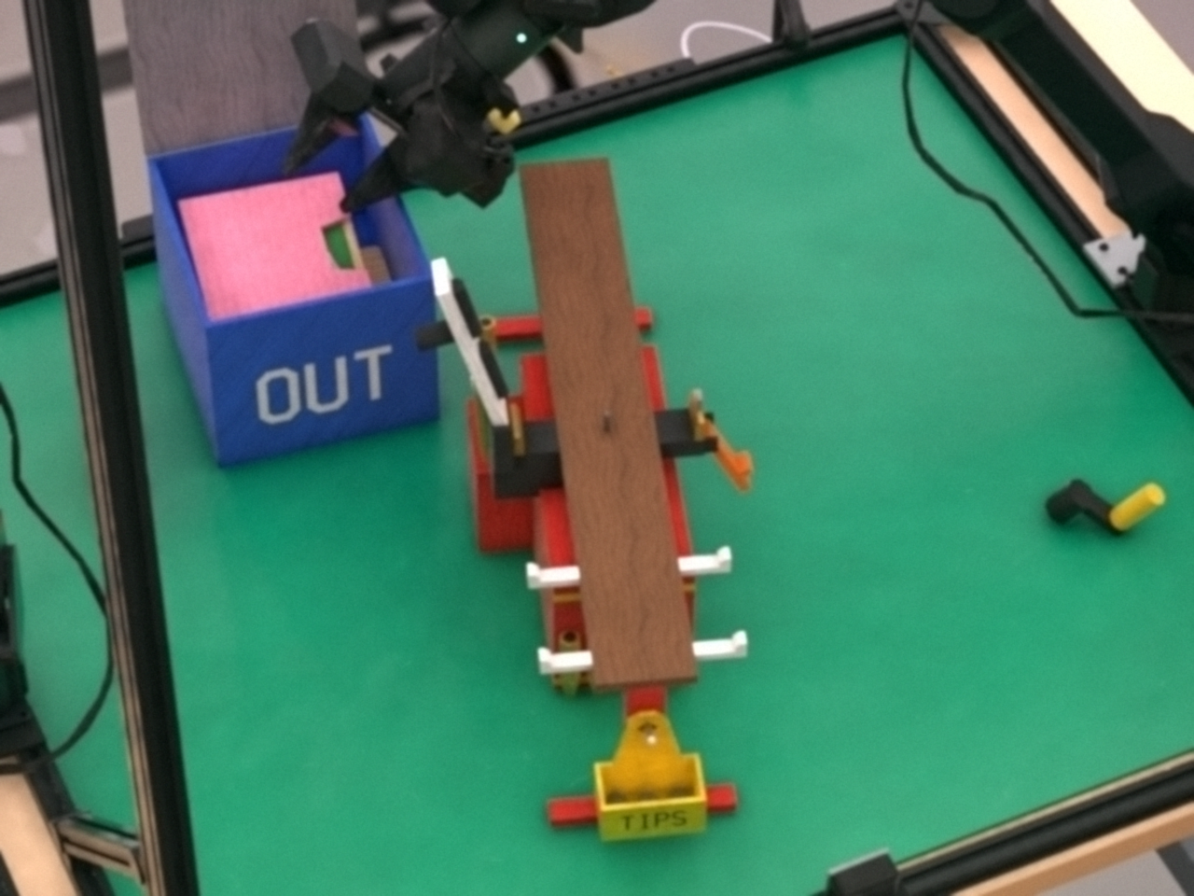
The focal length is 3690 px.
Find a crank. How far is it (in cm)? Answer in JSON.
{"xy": [1120, 518], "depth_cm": 252.2}
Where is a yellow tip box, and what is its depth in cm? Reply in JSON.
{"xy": [651, 763], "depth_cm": 232.1}
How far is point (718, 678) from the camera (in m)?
2.450
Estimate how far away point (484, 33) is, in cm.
245.3
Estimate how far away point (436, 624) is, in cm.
248.0
